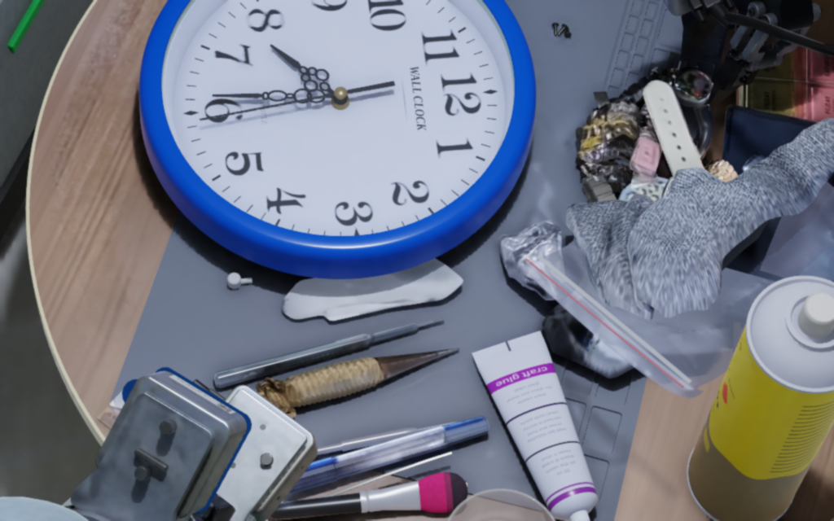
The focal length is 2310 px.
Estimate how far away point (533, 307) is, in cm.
141.1
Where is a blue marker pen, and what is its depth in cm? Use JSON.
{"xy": [388, 455], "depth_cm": 134.7}
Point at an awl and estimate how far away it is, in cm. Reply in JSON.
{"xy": [385, 367], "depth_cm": 137.6}
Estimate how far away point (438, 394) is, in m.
1.381
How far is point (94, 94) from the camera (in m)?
1.466
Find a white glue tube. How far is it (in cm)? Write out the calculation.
Location: (565, 467)
Opposite edges: (514, 439), (570, 417)
Apparent size = √((570 - 514)² + (439 - 417)²) = 60 px
Actual size ≈ 3.6 cm
Depth = focal length · actual size / apparent size = 2310 · 3.6 / 60 = 138.6 cm
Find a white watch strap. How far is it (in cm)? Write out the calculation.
Location: (675, 147)
Opposite edges: (656, 132), (685, 121)
Apparent size = √((685 - 656)² + (132 - 121)²) = 31 px
Actual size ≈ 2.0 cm
Depth = focal length · actual size / apparent size = 2310 · 2.0 / 31 = 149.0 cm
